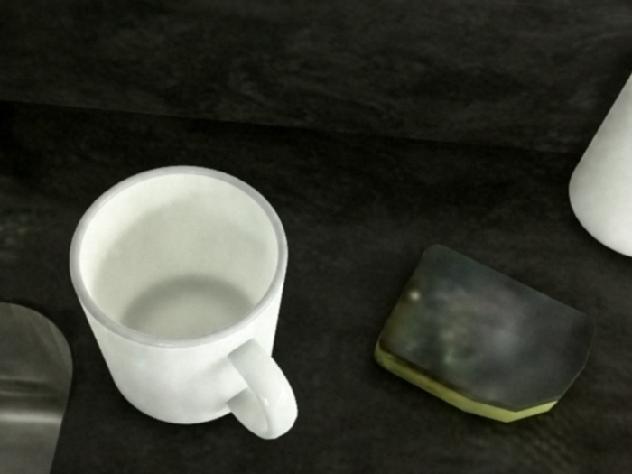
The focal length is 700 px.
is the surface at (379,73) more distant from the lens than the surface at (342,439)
yes
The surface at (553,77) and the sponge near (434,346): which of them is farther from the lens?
surface at (553,77)
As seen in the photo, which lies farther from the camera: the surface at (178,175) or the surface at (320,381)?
surface at (320,381)
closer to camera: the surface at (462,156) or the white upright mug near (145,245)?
white upright mug near (145,245)
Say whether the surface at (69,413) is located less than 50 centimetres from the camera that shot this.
yes
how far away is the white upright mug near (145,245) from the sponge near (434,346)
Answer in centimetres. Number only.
14
